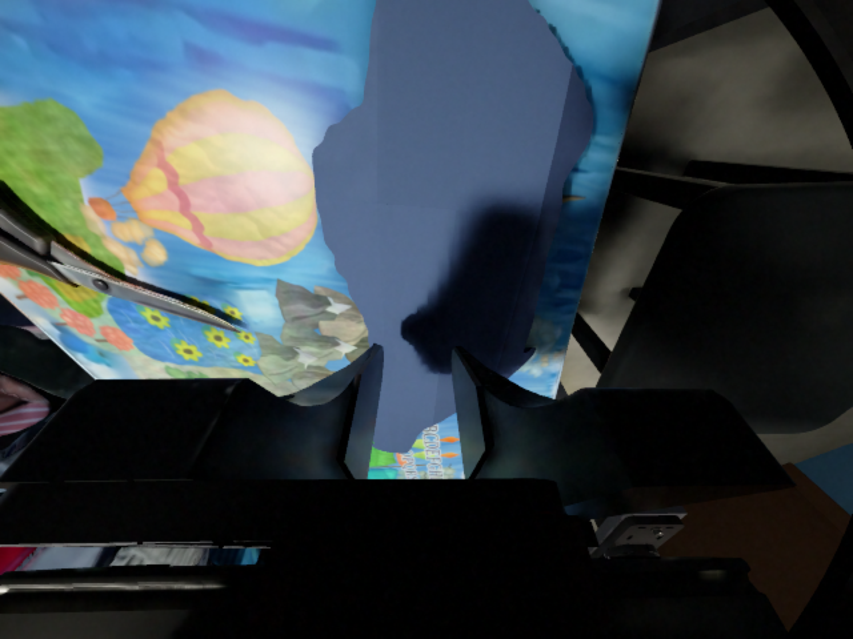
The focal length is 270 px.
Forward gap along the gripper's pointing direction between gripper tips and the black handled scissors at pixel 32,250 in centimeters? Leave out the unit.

5.4

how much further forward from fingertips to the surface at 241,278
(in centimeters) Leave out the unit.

5.3

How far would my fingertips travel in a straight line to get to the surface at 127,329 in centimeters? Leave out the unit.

22.6

